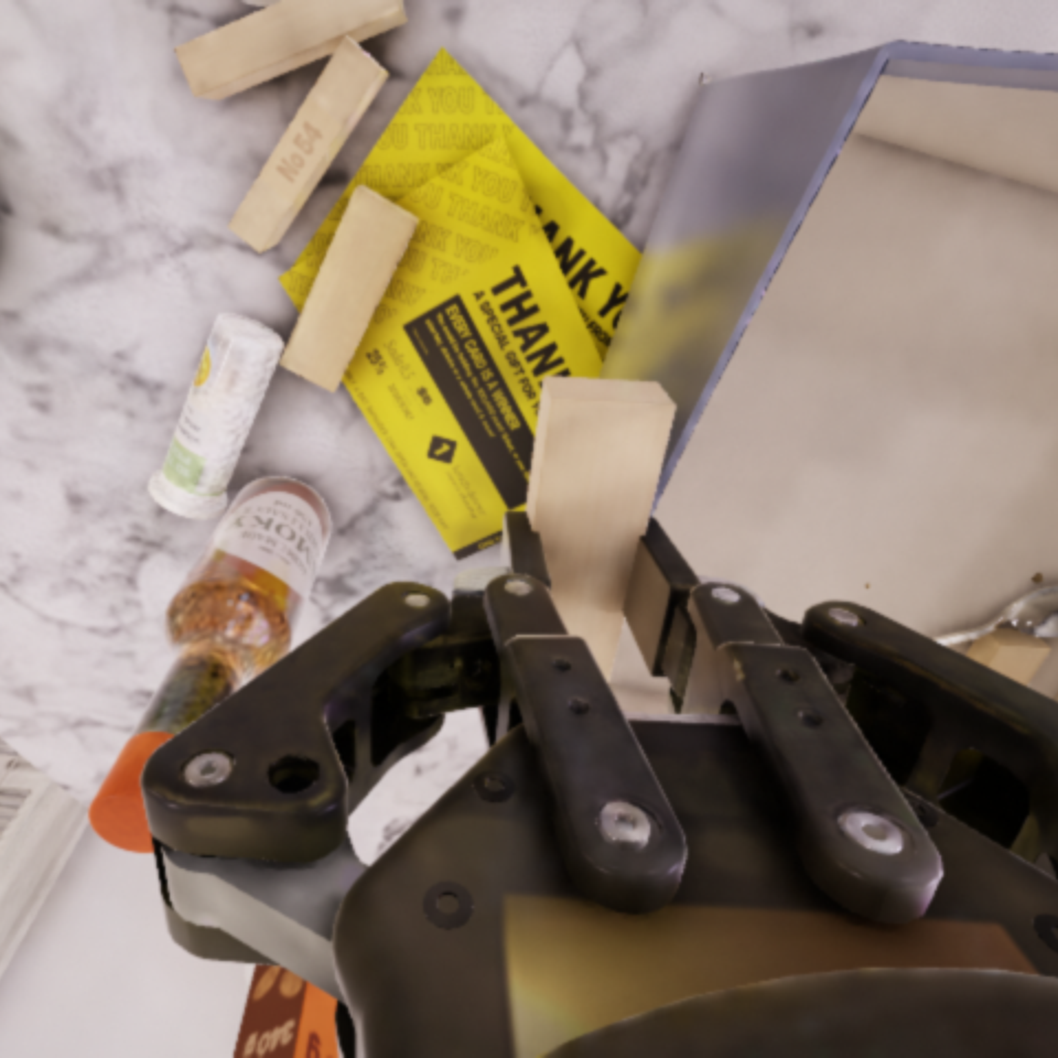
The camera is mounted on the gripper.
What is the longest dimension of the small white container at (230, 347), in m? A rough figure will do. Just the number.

0.08

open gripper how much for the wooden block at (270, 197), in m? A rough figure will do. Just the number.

0.02

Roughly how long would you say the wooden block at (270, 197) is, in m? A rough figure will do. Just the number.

0.08

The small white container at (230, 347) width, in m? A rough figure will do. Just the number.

0.03

